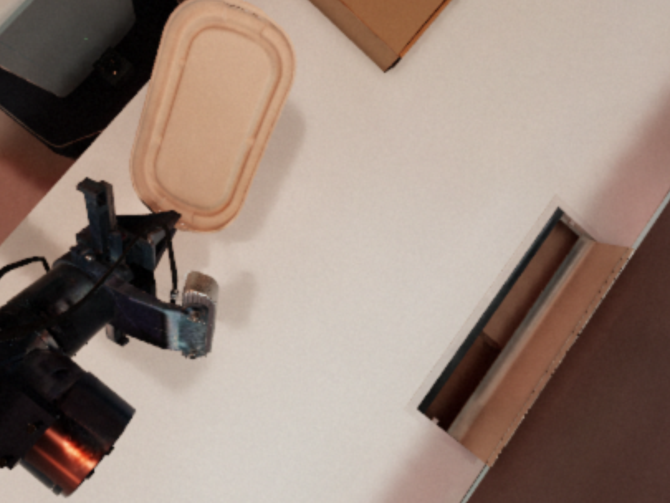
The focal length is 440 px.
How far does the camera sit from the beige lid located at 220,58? 0.364 m
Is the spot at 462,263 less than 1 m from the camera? yes
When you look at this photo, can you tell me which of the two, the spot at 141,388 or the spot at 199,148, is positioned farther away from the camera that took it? the spot at 141,388
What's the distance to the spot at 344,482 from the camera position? 0.635 m
